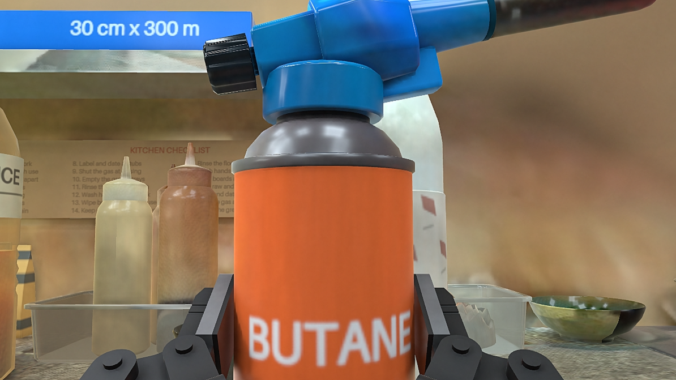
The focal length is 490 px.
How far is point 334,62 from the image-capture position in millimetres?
161

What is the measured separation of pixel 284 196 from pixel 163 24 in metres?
0.587

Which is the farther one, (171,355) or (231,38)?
(231,38)

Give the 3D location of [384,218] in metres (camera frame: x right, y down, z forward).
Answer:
(0.015, 0.009, 0.154)

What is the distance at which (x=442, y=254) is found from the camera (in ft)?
0.898

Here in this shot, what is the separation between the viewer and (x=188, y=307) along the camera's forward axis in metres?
0.539

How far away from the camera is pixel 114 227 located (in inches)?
22.20

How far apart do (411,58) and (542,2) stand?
5.4 cm

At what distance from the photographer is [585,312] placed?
60.7cm

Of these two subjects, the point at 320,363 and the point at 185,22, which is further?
the point at 185,22

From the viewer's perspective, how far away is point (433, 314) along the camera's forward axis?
15.9 centimetres

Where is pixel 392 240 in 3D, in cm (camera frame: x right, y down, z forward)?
(1.7, 1.6, 15.6)

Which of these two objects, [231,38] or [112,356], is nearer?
[112,356]

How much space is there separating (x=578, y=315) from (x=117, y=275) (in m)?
0.555

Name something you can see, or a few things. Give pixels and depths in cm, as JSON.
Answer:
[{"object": "green bowl", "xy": [594, 316], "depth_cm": 60.5}, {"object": "pale squeeze bottle", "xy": [130, 206], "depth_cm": 57.4}]

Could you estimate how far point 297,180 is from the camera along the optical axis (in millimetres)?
148

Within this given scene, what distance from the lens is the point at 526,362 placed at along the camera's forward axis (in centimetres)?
13.5

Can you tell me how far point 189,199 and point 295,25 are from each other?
43.0cm
